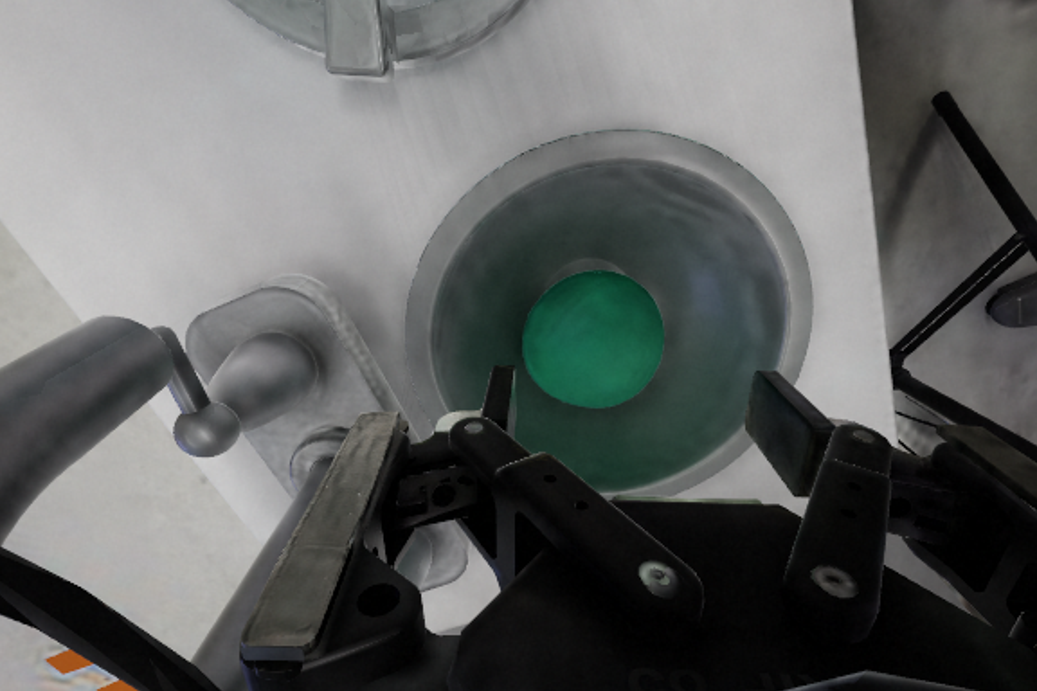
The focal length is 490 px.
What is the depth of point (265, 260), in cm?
18.7
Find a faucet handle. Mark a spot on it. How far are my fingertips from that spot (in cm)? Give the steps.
Where the fingertips would meet: pixel (625, 381), depth ≈ 17.2 cm
Faucet handle: pixel (269, 389), depth ≈ 16.2 cm
Forward = object depth − fingertip depth = 16.2 − 17.2 = -1.0 cm
Right of the fingertips ≈ -11.9 cm
Down from the fingertips ≈ 0.2 cm
Distance = √(forward² + right² + down²) = √((-1.0)² + (-11.9)² + 0.2²) = 11.9 cm
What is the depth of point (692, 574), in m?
0.07
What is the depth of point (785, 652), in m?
0.07
